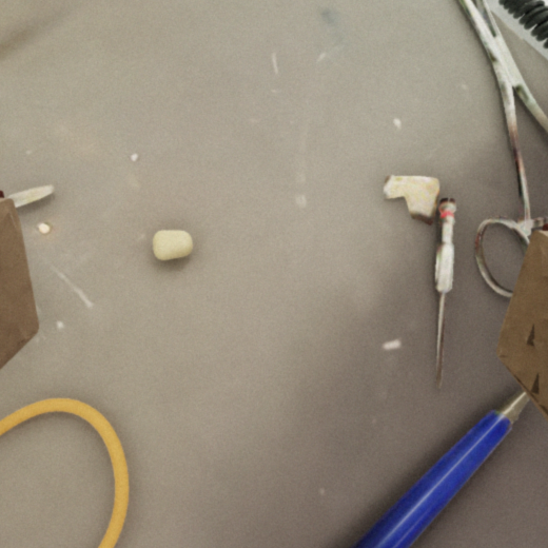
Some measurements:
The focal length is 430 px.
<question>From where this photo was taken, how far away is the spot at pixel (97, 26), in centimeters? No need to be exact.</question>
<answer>~15 cm</answer>
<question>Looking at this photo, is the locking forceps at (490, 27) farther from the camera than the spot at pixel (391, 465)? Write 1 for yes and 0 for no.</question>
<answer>1</answer>
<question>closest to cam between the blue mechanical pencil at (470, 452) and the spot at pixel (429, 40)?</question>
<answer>the blue mechanical pencil at (470, 452)</answer>
